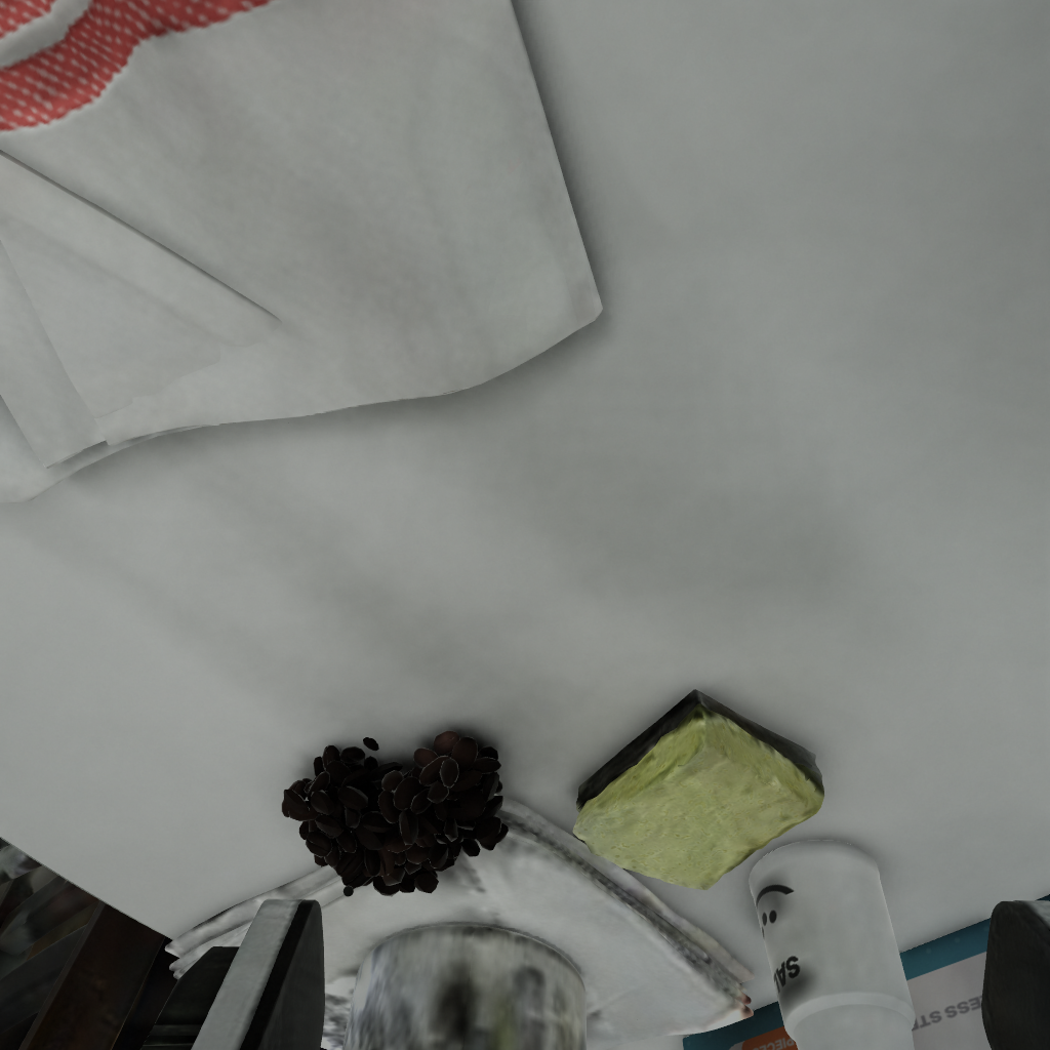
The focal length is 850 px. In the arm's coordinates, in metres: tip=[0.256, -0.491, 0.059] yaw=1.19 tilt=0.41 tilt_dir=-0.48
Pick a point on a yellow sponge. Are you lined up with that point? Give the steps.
Yellow sponge: at (695, 788)
Where the gripper would land: (610, 481)
Error right in the picture ≈ 0.029 m
Error up in the picture ≈ -0.089 m
Picture right, in the arm's axes = (cos(yaw), sin(yaw)) = (cos(1.19), sin(1.19)) = (0.372, 0.928)
Picture up, in the arm's axes = (-sin(yaw), cos(yaw)) = (-0.928, 0.372)
Move = error right × picture right + error up × picture up = 0.029 × (0.372, 0.928) + (-0.089) × (-0.928, 0.372) = (0.093, -0.006) m
New position = tip + move = (0.256, -0.491) + (0.093, -0.006) = (0.349, -0.497) m
Distance to move = √(0.093² + (-0.006)²) = 0.093 m
Lined up (within 0.02 m)? 0.093 ≥ 0.02, so no
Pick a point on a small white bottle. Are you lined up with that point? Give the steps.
Small white bottle: at (814, 983)
Where the gripper would land: (610, 481)
Error right in the picture ≈ 0.070 m
Error up in the picture ≈ -0.150 m
Picture right, in the arm's axes = (cos(yaw), sin(yaw)) = (cos(1.19), sin(1.19)) = (0.372, 0.928)
Picture up, in the arm's axes = (-sin(yaw), cos(yaw)) = (-0.928, 0.372)
Move = error right × picture right + error up × picture up = 0.070 × (0.372, 0.928) + (-0.150) × (-0.928, 0.372) = (0.165, 0.009) m
New position = tip + move = (0.256, -0.491) + (0.165, 0.009) = (0.421, -0.482) m
Distance to move = √(0.165² + 0.009²) = 0.165 m
Lined up (within 0.02 m)? 0.165 ≥ 0.02, so no
